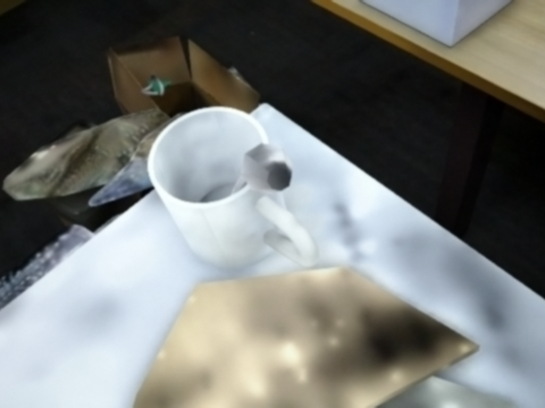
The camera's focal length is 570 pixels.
**The white mug located at [223, 223] is how far from the white spoon located at [274, 166]?
[a] 0.088 m
[b] 0.044 m**
[a] 0.088 m

**Point [271, 67] is how far from point [98, 107]?
[a] 0.613 m
[b] 1.244 m
[c] 0.302 m**
[a] 0.613 m

**Point [400, 212] is how far from point [506, 217]?
[a] 1.258 m
[b] 3.295 m
[c] 2.036 m**
[a] 1.258 m

**Point [24, 302] is how far from point [263, 145]?
[a] 0.129 m
[b] 0.339 m
[c] 0.209 m
[d] 0.548 m**
[c] 0.209 m

**I'd like the distance from the camera to the white spoon located at [274, 166].
[a] 0.453 m
[b] 0.228 m**
[b] 0.228 m

**Depth of the white mug located at [223, 223] from the viewer?
[a] 0.201 m
[b] 0.469 m
[c] 0.307 m**
[c] 0.307 m

**From the camera's point of view, which is nearer: point [477, 28] or point [263, 145]?
[a] point [263, 145]
[b] point [477, 28]**
[a] point [263, 145]

**Camera distance of point [271, 67]?
[a] 1.957 m
[b] 5.979 m
[c] 10.449 m
[d] 3.421 m**
[a] 1.957 m

